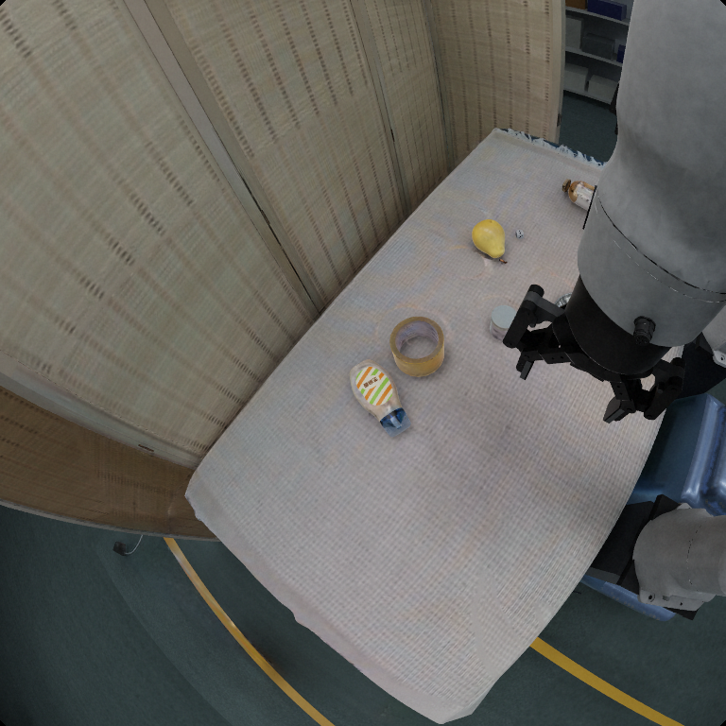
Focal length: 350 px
The yellow pear near (484, 238) has a depth from the camera of 26 inches.
Measured from the camera, the spot at (696, 494) is 17 inches away.
Comparing the spot at (157, 256) and the sauce bottle near (372, 385), the smaller distance from the camera belongs to the spot at (157, 256).
Measured from the camera, the spot at (345, 67) is 23 inches away.
The depth of the spot at (99, 337) is 17 inches.
The estimated depth of the spot at (568, 567) from the camera is 17 inches.
The spot at (697, 325) sits 4 inches from the camera.
The z-distance from the camera to the spot at (641, 210) is 4 inches.
